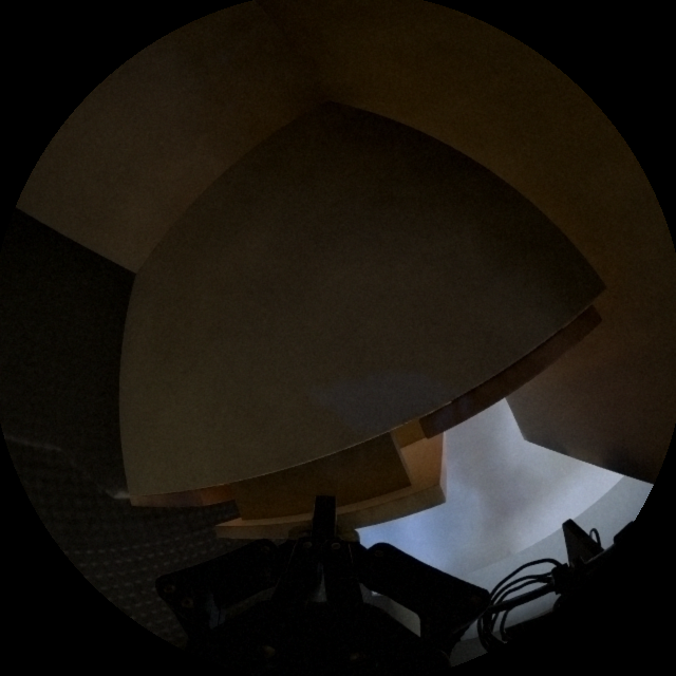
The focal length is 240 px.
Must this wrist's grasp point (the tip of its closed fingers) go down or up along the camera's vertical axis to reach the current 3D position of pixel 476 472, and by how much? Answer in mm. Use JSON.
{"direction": "down", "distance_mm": 381}

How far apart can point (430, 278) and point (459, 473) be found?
85.5 centimetres

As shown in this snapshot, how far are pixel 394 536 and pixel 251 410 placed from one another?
94.5 centimetres

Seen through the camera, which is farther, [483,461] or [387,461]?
[483,461]

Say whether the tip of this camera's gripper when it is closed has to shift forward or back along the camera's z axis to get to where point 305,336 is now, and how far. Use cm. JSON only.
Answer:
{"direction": "forward", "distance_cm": 4.7}

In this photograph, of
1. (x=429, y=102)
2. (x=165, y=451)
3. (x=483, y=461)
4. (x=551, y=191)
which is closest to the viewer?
(x=551, y=191)

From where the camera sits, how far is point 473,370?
116 millimetres

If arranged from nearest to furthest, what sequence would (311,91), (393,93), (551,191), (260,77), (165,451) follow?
(551,191) → (393,93) → (165,451) → (260,77) → (311,91)

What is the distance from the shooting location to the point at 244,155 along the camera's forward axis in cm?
38.1

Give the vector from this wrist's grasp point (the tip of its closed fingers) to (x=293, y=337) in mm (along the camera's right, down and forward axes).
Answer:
(-26, -104, 52)

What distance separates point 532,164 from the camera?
9.3 cm

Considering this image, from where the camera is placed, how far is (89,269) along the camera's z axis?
1.286ft

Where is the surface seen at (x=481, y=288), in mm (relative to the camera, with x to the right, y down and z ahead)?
(87, -30, 126)

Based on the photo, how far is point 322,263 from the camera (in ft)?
0.601

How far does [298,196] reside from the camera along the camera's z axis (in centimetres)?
22.9

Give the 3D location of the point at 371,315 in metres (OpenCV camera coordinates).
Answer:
(0.021, -0.015, 0.153)

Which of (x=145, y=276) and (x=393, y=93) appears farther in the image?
(x=145, y=276)

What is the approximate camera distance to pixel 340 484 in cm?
14.9

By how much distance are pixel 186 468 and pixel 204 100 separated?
23.52 inches

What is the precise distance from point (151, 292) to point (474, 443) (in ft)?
3.390

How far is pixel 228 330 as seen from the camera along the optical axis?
0.693 feet

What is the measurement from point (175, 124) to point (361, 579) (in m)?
0.646

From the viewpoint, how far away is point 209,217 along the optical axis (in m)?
0.330

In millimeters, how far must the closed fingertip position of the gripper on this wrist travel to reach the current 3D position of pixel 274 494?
70

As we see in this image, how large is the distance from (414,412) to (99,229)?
726 millimetres

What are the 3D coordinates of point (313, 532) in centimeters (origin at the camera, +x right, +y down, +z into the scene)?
(-1.2, 9.4, 8.9)
